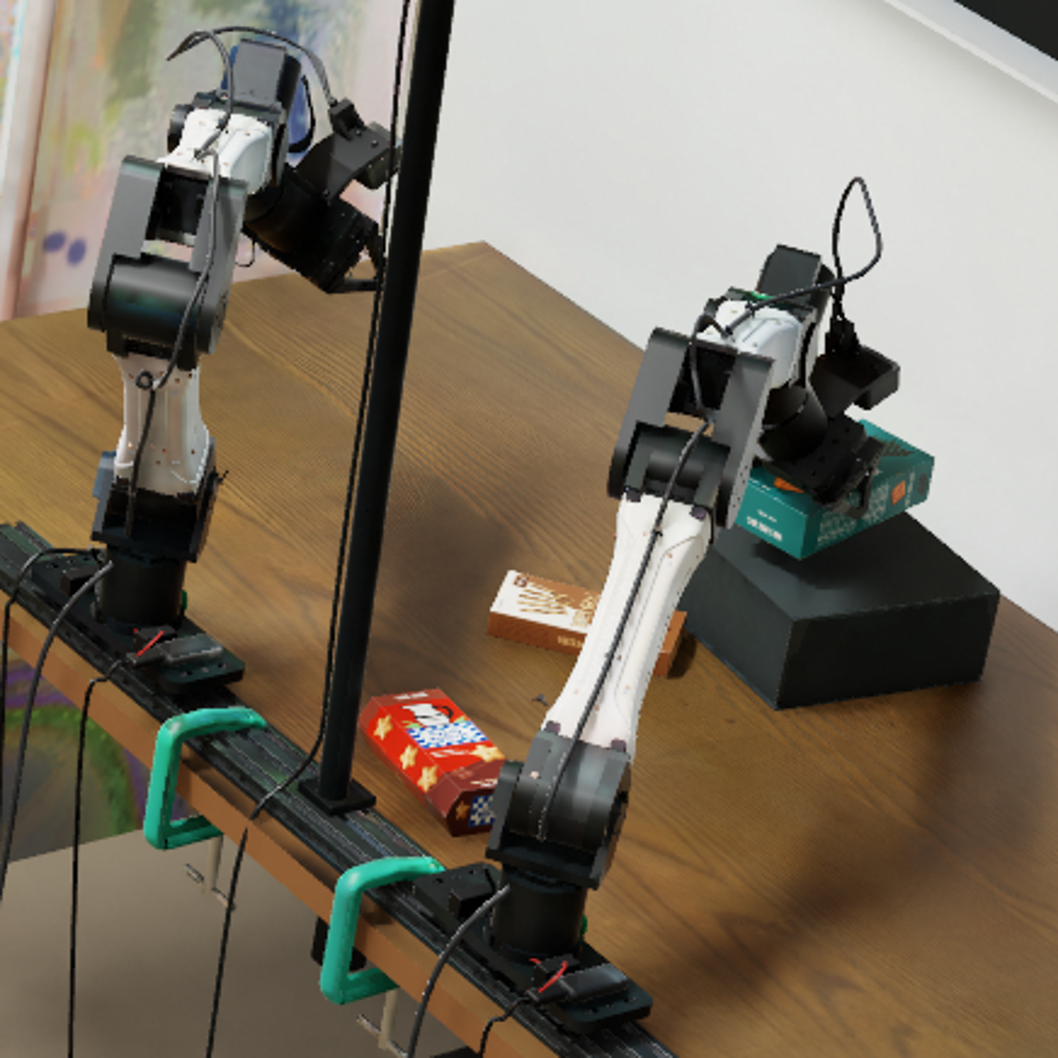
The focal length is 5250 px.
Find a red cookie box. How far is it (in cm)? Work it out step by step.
Location: (416, 729)
Opposite edges: (405, 788), (473, 724)
Apparent size = sqrt((473 - 405)^2 + (788 - 724)^2) = 93 px
True size: about 7.3 cm
Distance from the camera = focal length * true size / apparent size = 5250 * 7.3 / 93 = 412.1 cm
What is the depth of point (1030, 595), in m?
4.460
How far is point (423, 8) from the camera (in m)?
3.546
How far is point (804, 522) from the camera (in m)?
4.108
